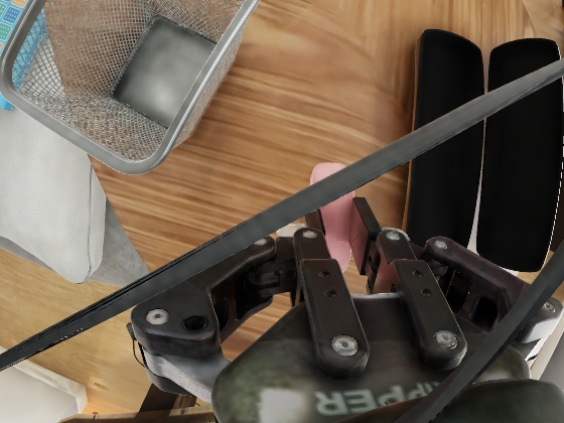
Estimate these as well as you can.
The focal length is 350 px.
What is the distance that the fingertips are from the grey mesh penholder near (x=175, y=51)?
I estimate 6 inches.
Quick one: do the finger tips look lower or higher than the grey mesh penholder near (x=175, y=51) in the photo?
In the photo, the finger tips appear lower than the grey mesh penholder near (x=175, y=51).
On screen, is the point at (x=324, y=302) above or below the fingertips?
The point at (x=324, y=302) appears below the fingertips in the photo.
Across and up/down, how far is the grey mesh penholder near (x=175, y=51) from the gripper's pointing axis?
Move 4 inches to the left and 3 inches up.
